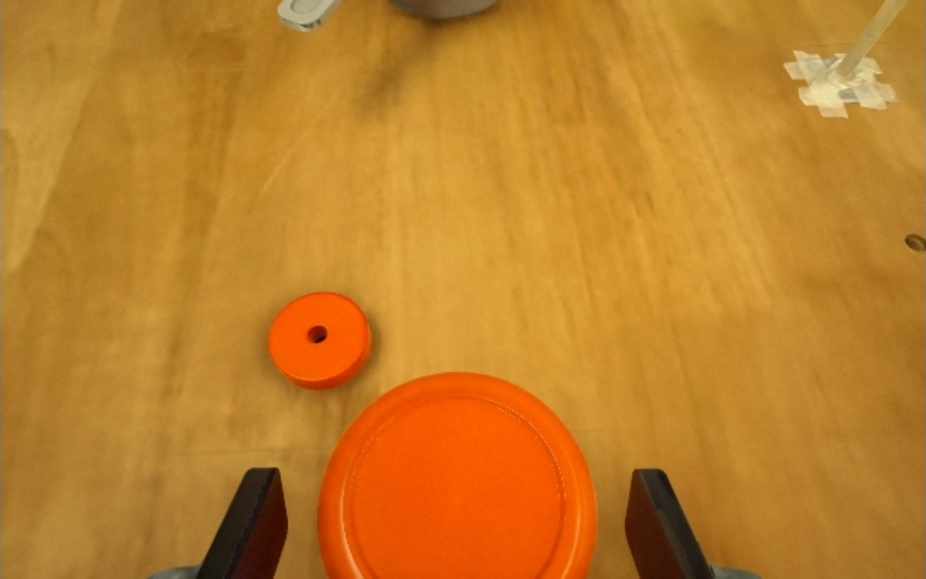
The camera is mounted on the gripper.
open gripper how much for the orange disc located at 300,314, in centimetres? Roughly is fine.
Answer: roughly 4 cm
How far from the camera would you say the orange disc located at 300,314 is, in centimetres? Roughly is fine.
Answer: roughly 22 cm
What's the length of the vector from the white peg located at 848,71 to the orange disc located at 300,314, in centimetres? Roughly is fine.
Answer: roughly 29 cm
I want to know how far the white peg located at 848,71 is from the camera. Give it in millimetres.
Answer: roughly 293 mm
